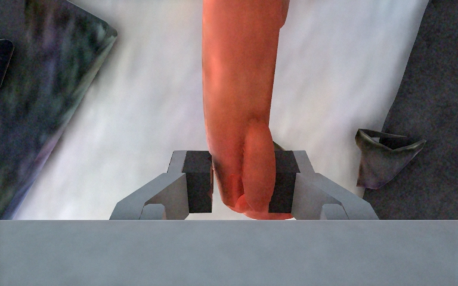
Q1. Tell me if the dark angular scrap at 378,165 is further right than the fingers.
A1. yes

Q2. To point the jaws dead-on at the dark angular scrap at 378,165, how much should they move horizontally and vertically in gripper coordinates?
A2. Right 9 centimetres, down 4 centimetres.

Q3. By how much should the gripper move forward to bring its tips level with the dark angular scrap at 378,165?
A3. 5 centimetres.

